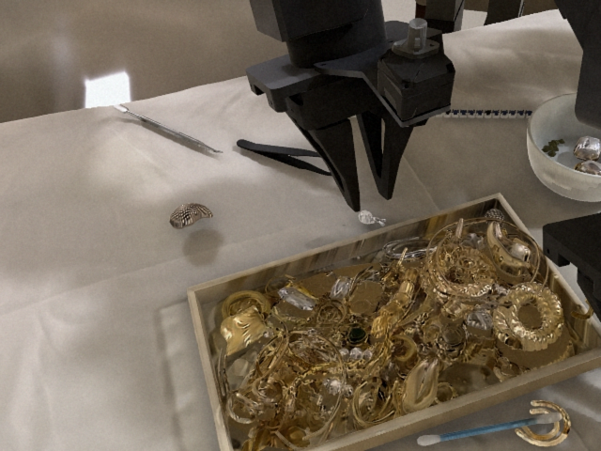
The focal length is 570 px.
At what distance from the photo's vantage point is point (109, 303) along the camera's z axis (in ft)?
1.248

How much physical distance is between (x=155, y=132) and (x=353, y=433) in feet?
1.025

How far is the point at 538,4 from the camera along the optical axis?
1.189 m

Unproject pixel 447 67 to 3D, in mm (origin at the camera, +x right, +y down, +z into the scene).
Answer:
(62, -67, 242)

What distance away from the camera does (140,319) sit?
0.371 meters

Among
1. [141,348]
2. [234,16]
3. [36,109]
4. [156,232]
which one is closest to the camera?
[141,348]

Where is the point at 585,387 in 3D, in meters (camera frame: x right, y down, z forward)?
(0.156, 0.089, 0.313)

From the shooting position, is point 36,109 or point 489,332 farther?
point 36,109

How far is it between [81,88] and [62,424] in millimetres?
384

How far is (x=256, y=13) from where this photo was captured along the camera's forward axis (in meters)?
0.322

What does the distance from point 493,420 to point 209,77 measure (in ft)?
1.409

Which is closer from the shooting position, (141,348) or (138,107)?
(141,348)

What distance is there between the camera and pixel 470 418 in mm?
308

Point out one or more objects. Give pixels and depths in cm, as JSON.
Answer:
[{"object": "black curved tweezers", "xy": [279, 154], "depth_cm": 45.4}, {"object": "ribbed gold jewellery", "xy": [545, 299], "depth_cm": 33.2}, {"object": "silver blue jewellery chain", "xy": [471, 113], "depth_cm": 45.7}, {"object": "blue cotton swab", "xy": [558, 416], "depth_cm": 29.5}, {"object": "checkered curved earring", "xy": [186, 210], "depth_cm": 40.0}]

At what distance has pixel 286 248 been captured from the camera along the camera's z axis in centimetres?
39.6

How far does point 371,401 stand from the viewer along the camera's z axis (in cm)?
30.9

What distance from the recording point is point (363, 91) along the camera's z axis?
312 mm

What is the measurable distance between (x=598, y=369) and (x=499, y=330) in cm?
5.9
